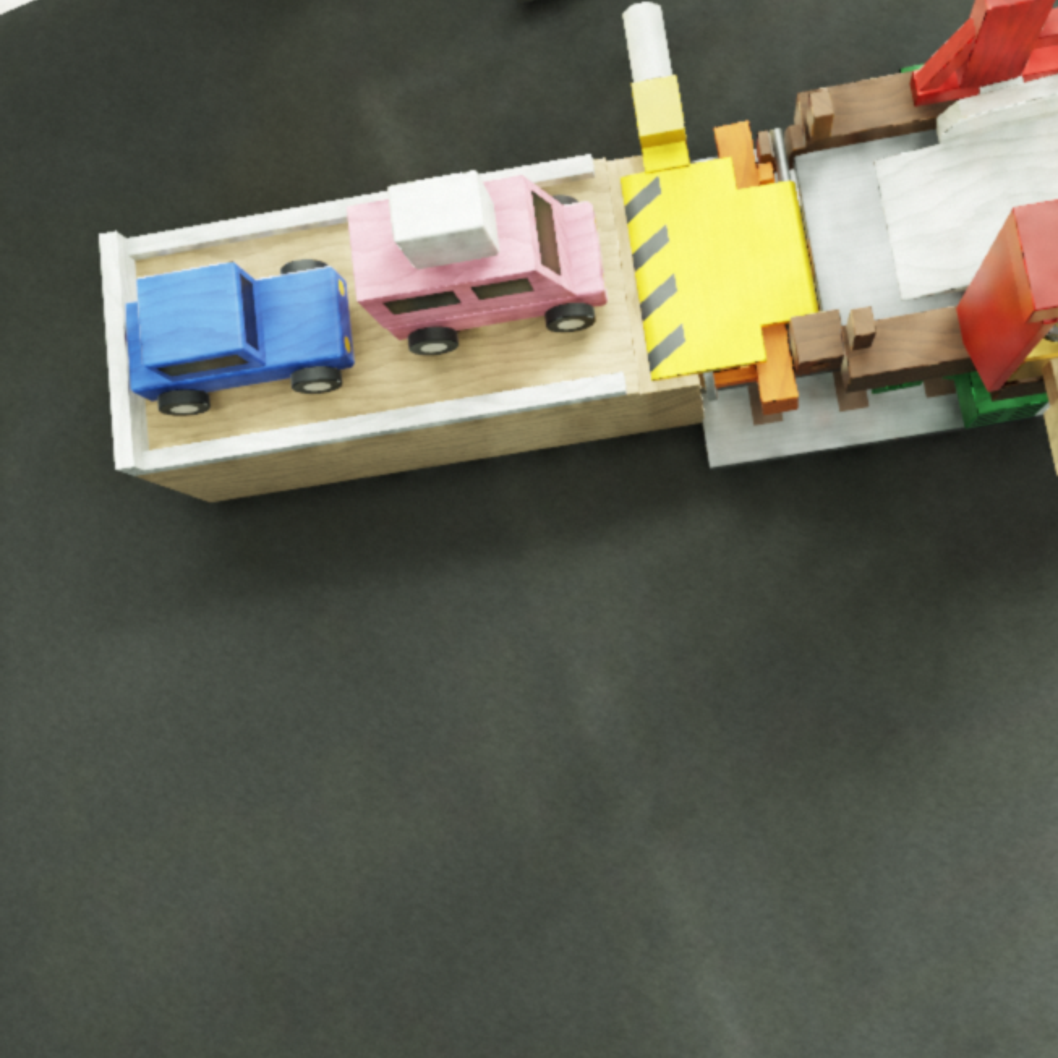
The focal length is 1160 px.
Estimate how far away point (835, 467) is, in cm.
39.4
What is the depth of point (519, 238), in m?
0.32
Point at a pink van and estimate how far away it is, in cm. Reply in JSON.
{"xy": [454, 234], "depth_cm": 29.8}
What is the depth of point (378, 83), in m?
0.43
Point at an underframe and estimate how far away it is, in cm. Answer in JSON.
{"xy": [853, 235], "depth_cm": 35.0}
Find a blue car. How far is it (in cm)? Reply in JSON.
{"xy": [229, 339], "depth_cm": 32.7}
